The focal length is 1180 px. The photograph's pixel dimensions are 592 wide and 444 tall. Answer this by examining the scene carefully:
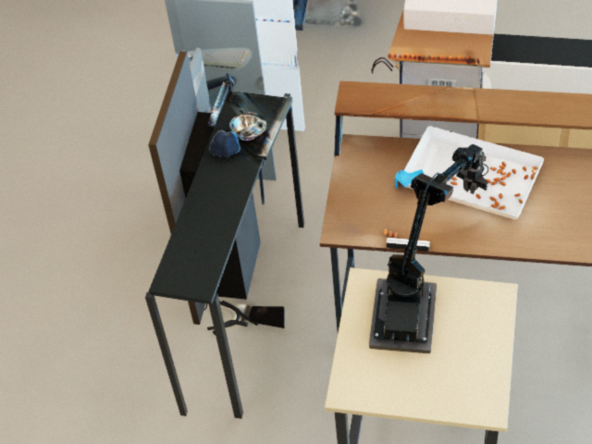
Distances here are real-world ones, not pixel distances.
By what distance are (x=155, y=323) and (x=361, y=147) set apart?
82.9 cm

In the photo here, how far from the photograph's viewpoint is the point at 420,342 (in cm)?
321.5

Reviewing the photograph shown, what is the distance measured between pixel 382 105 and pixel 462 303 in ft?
2.239

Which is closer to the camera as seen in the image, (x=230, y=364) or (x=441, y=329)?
(x=441, y=329)

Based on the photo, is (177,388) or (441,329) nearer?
(441,329)

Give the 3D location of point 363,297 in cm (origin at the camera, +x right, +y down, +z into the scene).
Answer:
(19.0, 21.4, 335.9)

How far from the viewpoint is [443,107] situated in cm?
358.6

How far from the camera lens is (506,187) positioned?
3523 mm

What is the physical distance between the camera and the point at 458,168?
10.594 feet

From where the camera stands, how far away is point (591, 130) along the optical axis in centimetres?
409.9

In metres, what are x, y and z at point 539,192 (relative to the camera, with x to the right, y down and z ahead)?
(0.721, -0.086, 3.504)

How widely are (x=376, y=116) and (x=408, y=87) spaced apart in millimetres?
149

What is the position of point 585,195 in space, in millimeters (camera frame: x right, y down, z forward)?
(853, -78, 3484)

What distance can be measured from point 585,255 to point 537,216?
0.617ft

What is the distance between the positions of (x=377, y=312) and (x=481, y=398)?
14.73 inches

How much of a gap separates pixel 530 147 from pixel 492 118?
16.9 centimetres

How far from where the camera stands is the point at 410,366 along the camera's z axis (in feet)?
10.517

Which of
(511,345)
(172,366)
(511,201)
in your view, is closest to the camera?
(511,345)

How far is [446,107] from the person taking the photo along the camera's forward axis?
3585mm

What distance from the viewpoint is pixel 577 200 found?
136.84 inches

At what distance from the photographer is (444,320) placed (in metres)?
3.290

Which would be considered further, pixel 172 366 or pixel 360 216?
pixel 172 366

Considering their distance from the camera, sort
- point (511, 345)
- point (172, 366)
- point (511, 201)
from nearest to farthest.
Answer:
point (511, 345), point (511, 201), point (172, 366)
